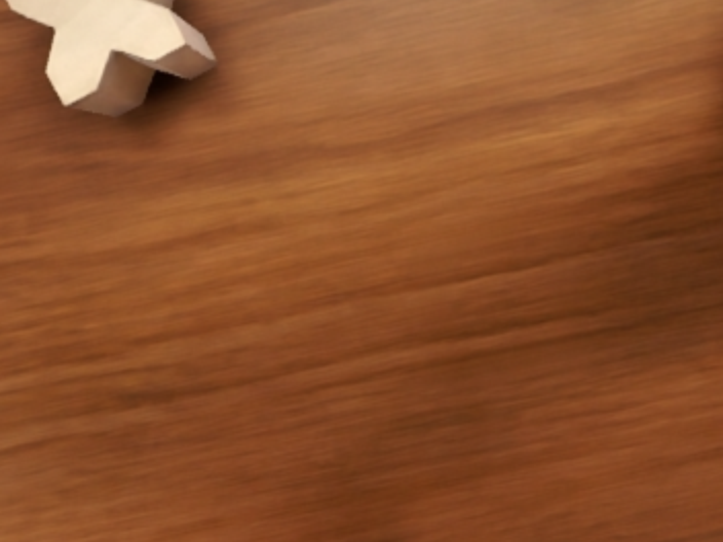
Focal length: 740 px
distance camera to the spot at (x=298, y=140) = 15.1 cm.
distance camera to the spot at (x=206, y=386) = 15.9 cm.
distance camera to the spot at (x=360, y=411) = 15.9 cm.
